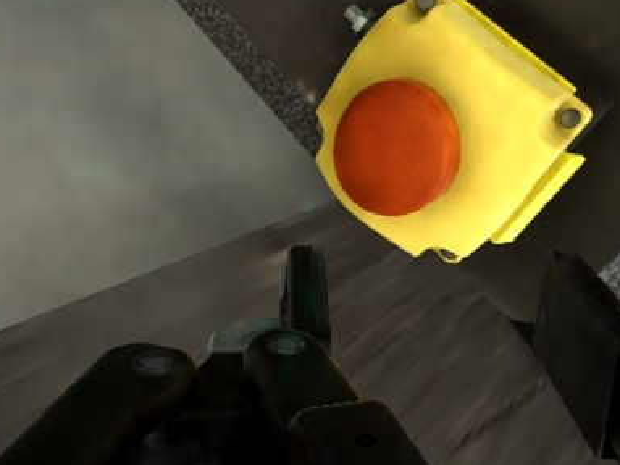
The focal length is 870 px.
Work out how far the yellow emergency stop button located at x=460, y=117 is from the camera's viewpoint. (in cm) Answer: 26.9
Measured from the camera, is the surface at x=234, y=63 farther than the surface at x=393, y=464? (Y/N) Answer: Y.
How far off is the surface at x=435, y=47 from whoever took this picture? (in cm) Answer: 27.1
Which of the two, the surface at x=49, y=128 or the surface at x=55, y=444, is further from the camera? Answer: surface at x=49, y=128
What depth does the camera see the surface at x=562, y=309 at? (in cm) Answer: 15.9
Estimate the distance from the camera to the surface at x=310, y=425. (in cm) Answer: 10.0
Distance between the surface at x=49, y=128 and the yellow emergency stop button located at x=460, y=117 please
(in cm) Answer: 70.0
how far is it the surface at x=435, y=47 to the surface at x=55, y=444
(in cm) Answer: 20.0
